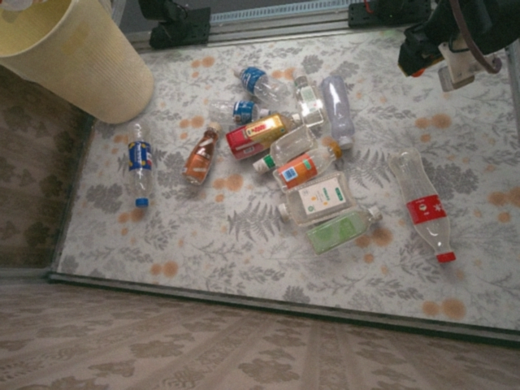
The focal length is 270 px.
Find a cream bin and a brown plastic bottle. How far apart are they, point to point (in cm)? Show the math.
Cream bin: pixel (119, 89), depth ≈ 71.6 cm
Brown plastic bottle: pixel (203, 149), depth ≈ 67.7 cm
Offset across the image ≈ 28.4 cm
Depth offset = 71.6 - 67.7 = 3.9 cm
Total distance = √(offset across the image² + depth offset²) = √(28.4² + 3.9²) = 28.7 cm
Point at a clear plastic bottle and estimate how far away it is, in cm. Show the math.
Pixel: (430, 226)
Edges: (399, 150), (446, 255)
Apparent size = √((446 - 399)² + (255 - 150)²) = 115 px
Actual size ≈ 22.1 cm
Depth = focal length × actual size / apparent size = 270 × 22.1 / 115 = 51.9 cm
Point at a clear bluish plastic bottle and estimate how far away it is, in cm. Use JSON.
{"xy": [334, 99], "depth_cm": 62.9}
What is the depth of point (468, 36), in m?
0.311
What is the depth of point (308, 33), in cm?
76.8
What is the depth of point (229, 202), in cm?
68.1
